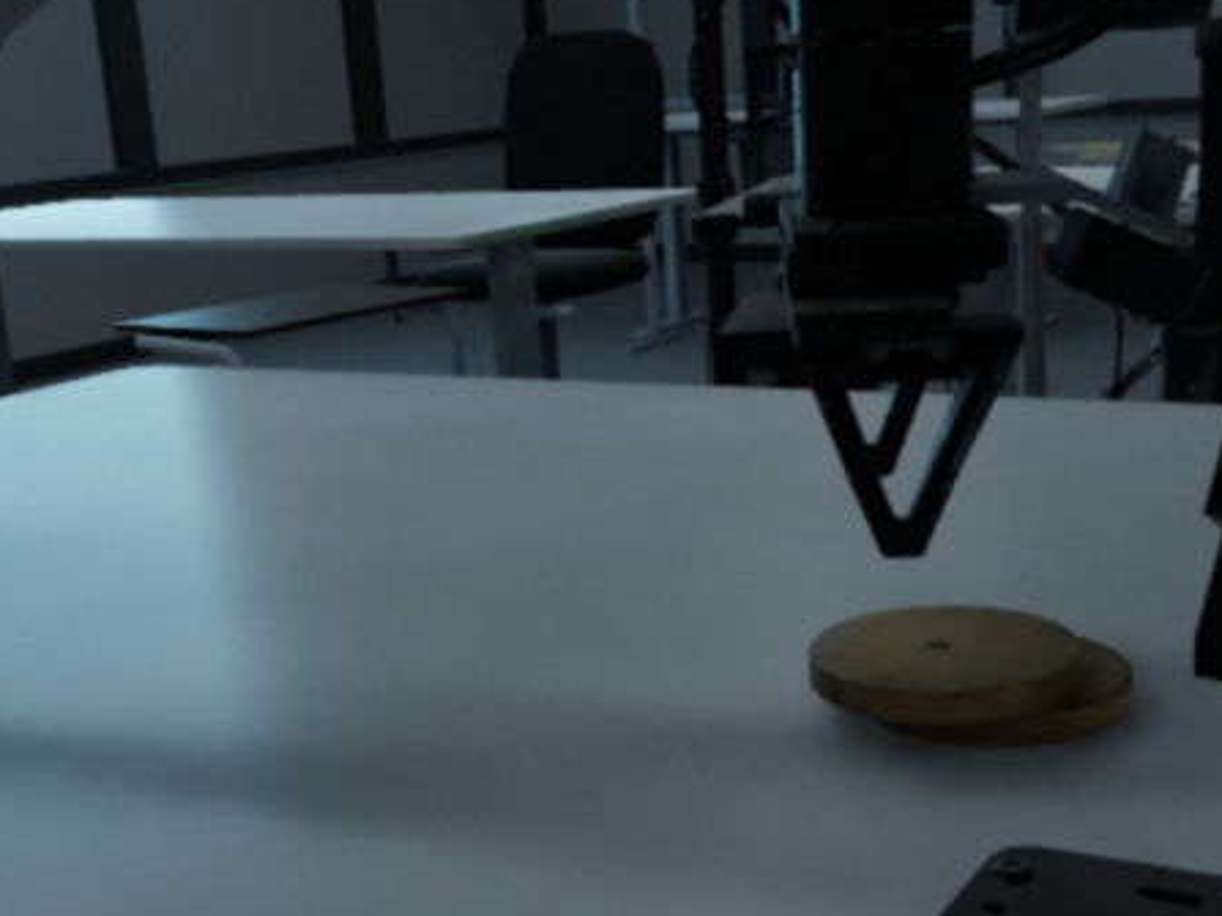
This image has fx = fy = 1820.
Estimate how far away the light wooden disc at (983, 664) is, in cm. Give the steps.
Physical size ≈ 8.7 cm
Opposite edges: (809, 664), (1079, 664)
Apparent size = 1079 - 809 = 270 px
Distance = focal length × physical size / apparent size = 1820 × 8.7 / 270 = 58.6 cm
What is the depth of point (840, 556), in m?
0.810
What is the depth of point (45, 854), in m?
0.545
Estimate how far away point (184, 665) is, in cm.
71.3
